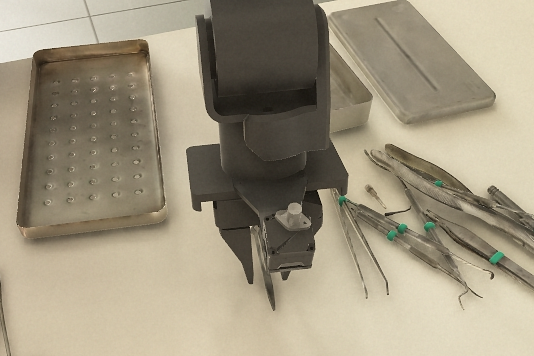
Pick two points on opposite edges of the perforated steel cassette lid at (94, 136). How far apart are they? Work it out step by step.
Actual size ~ 12.8 cm
Edge pixels: (24, 145), (157, 130)
Size in the image = sqrt((157 - 24)**2 + (145 - 130)**2) = 134 px
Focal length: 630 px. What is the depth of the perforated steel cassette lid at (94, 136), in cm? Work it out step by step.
Depth = focal length * actual size / size in the image = 630 * 12.8 / 134 = 60.2 cm
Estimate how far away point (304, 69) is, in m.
0.36
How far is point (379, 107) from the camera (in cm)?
62.9
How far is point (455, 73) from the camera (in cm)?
64.2
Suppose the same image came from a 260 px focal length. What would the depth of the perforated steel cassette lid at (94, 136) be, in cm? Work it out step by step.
Depth = focal length * actual size / size in the image = 260 * 12.8 / 134 = 24.8 cm
